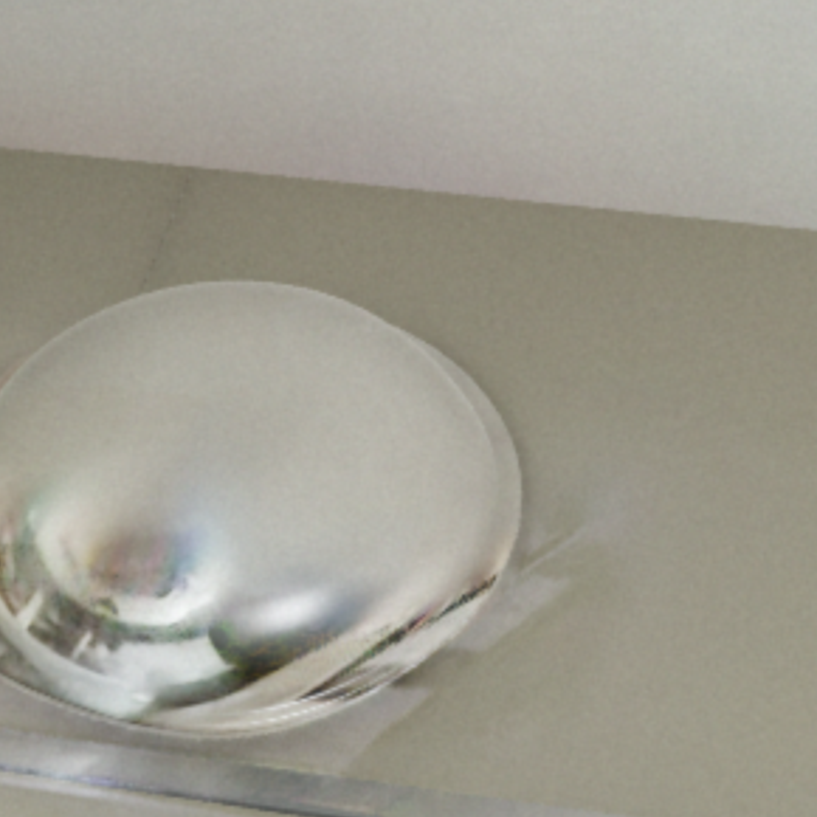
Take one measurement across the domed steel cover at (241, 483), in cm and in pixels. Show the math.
Real size ≈ 29.7 cm
Endpoints: (121, 724), (335, 296)
Apparent size = √((335 - 121)² + (724 - 296)²) = 479 px
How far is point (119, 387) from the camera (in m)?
1.343
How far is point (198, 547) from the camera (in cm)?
126.3
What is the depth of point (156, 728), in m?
1.272
